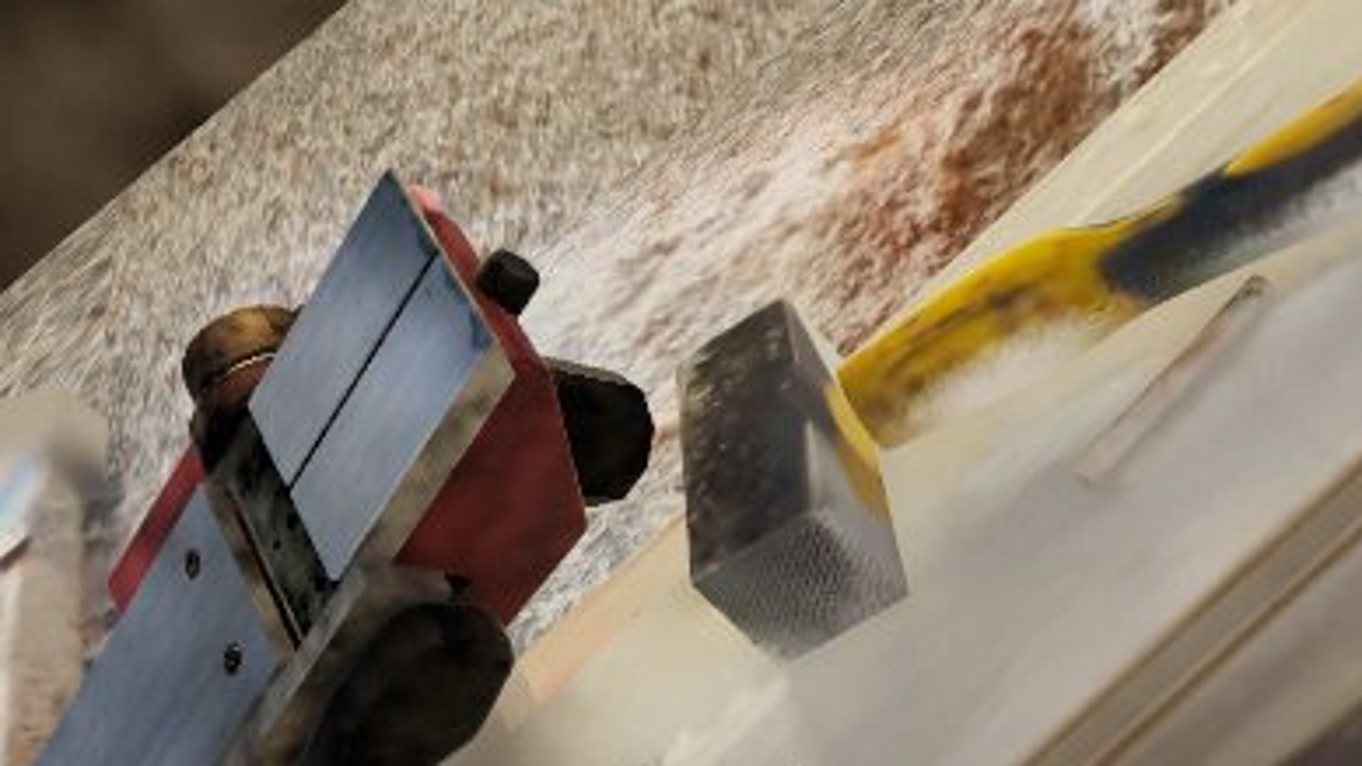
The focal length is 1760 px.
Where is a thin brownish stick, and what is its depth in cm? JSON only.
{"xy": [1258, 285], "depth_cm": 47.4}
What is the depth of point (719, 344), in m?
0.54
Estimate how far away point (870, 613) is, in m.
0.49
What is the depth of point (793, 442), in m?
0.48
